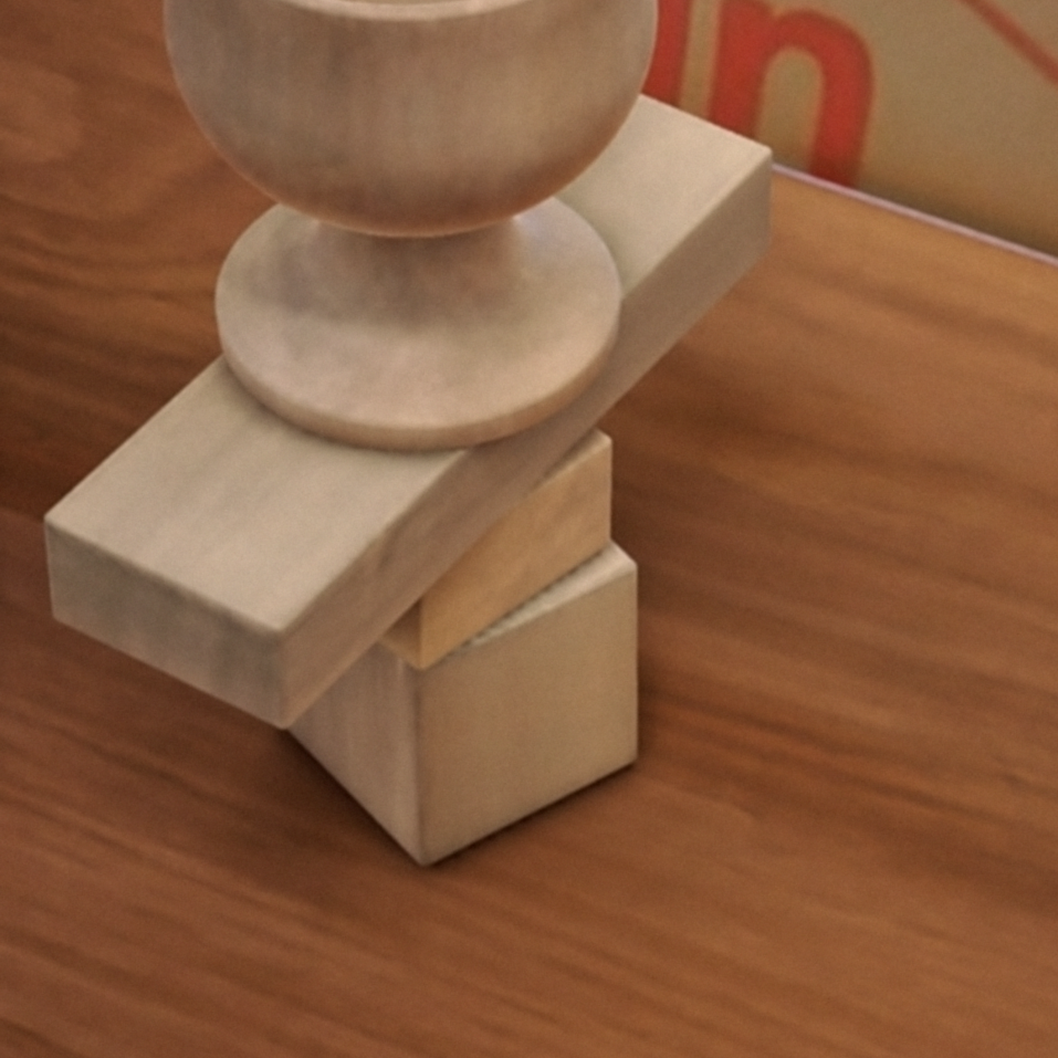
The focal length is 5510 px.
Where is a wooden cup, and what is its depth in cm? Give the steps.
Location: (416, 125)
Opposite edges: (180, 91), (640, 91)
Size in the image = 640 - 180 = 460 px
Actual size ~ 4.4 cm
Distance from the camera = focal length * actual size / size in the image = 5510 * 4.4 / 460 = 52.7 cm
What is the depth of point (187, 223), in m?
0.672
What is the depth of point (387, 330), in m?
0.552
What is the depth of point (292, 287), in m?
0.558
